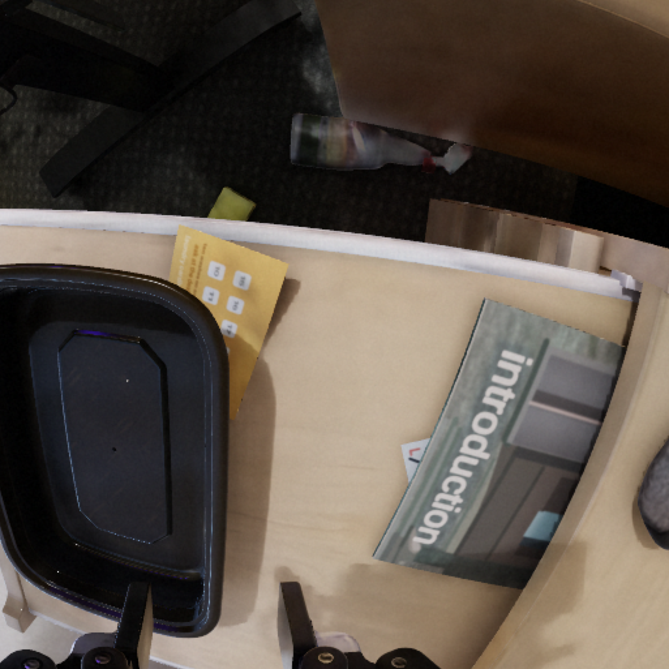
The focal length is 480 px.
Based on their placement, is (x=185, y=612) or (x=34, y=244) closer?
(x=34, y=244)

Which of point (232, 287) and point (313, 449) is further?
point (313, 449)

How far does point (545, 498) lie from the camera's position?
0.239 m

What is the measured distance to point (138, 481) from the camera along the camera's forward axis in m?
0.251

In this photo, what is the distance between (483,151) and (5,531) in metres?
0.897

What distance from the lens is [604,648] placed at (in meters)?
0.234

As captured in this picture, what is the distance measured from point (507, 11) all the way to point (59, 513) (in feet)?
1.327

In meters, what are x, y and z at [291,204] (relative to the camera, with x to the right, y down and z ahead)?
(-0.076, -0.245, 0.884)

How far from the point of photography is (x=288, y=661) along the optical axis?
11.7 centimetres

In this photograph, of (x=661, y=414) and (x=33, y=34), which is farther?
(x=33, y=34)

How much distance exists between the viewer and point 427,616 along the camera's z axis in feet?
0.900

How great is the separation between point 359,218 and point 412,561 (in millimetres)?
716

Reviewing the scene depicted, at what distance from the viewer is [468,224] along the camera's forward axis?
0.482m

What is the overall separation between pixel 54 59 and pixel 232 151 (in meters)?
0.447

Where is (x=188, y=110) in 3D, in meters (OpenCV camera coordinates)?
(-0.266, -0.439, 0.836)

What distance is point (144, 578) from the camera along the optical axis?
0.269 m

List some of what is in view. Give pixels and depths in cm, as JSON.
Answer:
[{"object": "black container", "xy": [103, 360], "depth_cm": 22.8}, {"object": "spray bottle", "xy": [348, 136], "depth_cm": 79.0}]

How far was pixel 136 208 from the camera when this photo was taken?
0.900 metres
